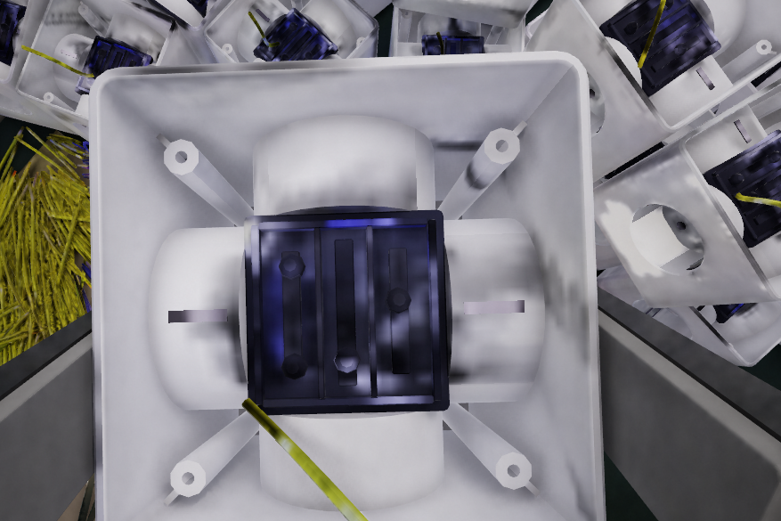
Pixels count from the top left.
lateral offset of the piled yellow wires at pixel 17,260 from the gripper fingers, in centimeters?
25.2 to the left

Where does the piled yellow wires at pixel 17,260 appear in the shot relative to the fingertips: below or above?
above

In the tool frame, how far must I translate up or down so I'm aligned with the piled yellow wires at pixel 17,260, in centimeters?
5.1 down

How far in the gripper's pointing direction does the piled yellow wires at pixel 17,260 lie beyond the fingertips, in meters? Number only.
0.225

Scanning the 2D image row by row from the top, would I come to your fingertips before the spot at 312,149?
no

